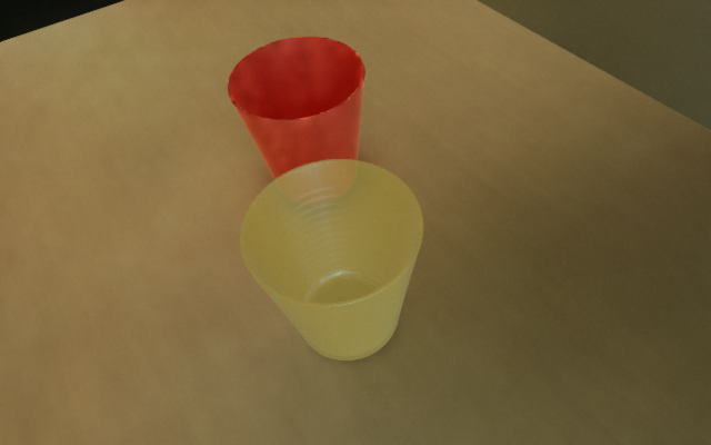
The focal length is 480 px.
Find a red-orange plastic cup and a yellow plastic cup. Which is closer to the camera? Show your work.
Red-orange plastic cup: pixel (297, 85), depth ≈ 31.0 cm
Yellow plastic cup: pixel (308, 234), depth ≈ 25.0 cm
Compare the depths: 25.0 < 31.0
Closer to the camera: yellow plastic cup
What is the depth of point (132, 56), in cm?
44.4
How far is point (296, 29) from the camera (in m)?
0.450
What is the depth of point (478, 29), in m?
0.426
